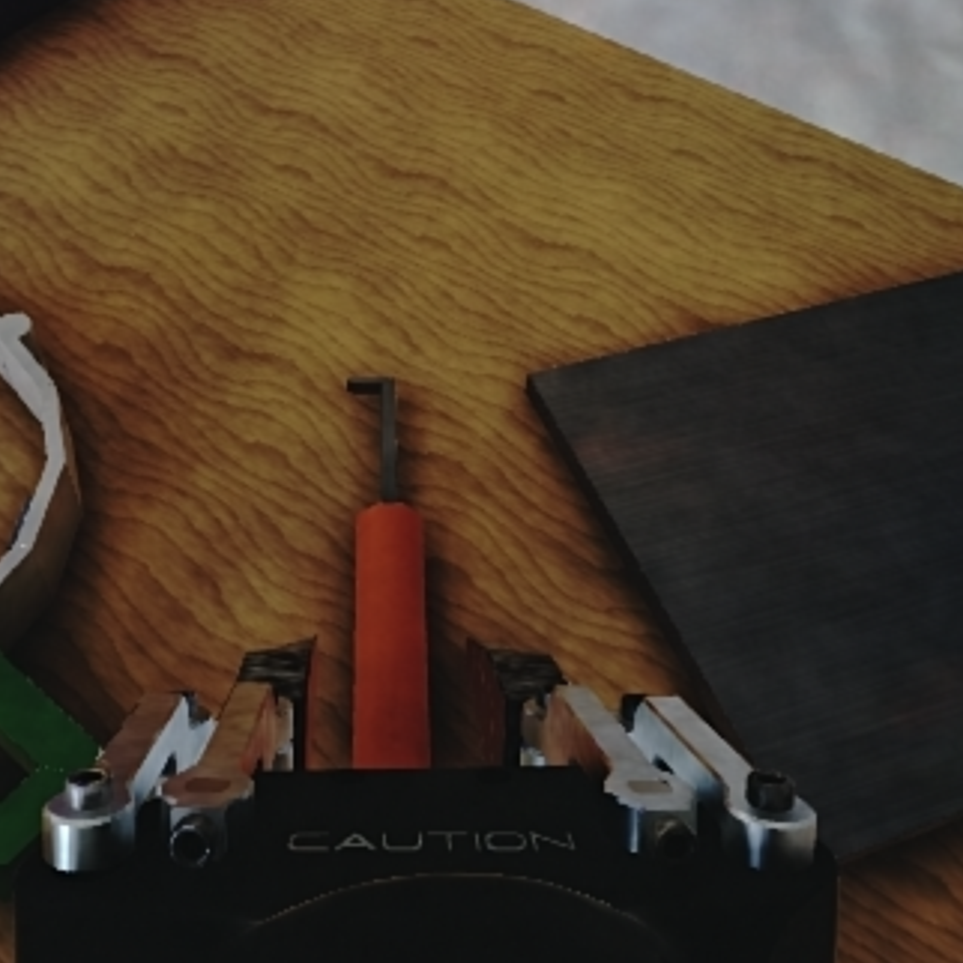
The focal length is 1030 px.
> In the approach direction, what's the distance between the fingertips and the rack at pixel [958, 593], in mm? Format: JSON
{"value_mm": 26}
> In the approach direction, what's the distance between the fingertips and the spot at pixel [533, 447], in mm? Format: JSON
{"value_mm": 71}
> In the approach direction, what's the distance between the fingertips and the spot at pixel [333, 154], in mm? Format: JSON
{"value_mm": 172}
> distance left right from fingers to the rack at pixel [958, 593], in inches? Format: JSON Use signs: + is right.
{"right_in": 5.8}
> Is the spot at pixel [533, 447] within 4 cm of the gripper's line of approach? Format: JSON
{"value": false}
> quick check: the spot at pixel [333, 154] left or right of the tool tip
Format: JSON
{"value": "left"}
